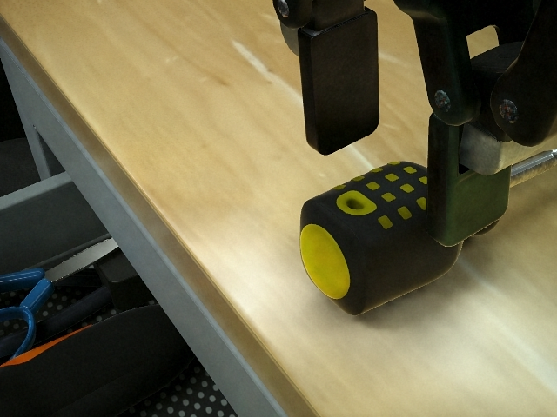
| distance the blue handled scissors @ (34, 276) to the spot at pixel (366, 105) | 0.236 meters |
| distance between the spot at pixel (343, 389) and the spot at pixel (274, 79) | 0.154 meters |
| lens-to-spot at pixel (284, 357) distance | 0.248 meters |
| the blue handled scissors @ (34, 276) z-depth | 0.435 meters |
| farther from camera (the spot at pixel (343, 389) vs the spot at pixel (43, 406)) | the spot at pixel (43, 406) |
